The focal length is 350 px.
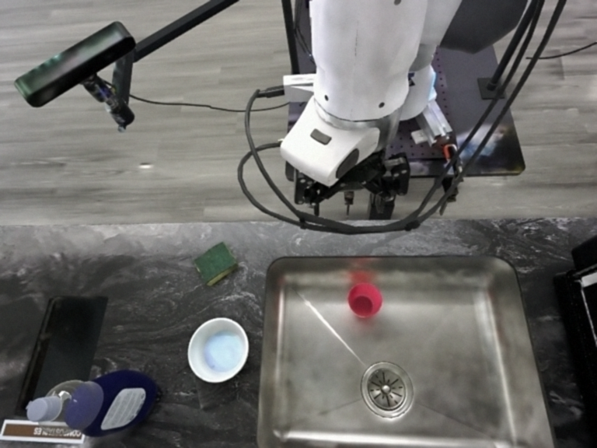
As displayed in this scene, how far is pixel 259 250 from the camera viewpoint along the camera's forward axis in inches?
31.84

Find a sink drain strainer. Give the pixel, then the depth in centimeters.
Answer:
(384,388), 80.7 centimeters

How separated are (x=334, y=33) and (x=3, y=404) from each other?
3.110 feet

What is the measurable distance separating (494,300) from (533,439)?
278 mm

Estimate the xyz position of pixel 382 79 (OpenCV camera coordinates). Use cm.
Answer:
(6.7, -11.5, 27.9)

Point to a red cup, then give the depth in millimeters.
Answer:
(365, 293), 873 millimeters

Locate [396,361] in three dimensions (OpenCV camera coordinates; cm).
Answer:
(22.9, 32.1, 82.2)

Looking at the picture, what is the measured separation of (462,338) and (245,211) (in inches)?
49.90

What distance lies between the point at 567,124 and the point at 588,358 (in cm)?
172.8

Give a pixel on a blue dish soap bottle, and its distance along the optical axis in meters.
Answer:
(79,400), 0.497 meters

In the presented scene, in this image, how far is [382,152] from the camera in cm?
37.8

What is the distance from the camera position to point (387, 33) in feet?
0.808

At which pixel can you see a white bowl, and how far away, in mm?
[228, 351], 712 mm

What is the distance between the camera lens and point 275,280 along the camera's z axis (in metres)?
0.887

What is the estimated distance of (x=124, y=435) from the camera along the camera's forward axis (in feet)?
2.239

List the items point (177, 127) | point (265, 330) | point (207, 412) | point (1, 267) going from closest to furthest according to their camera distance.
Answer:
point (207, 412) → point (265, 330) → point (1, 267) → point (177, 127)

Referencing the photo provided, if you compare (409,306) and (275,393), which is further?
(409,306)

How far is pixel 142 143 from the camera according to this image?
2.106m

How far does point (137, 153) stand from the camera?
2.078 metres

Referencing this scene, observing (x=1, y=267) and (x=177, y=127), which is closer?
(x=1, y=267)

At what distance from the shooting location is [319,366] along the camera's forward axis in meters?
0.829
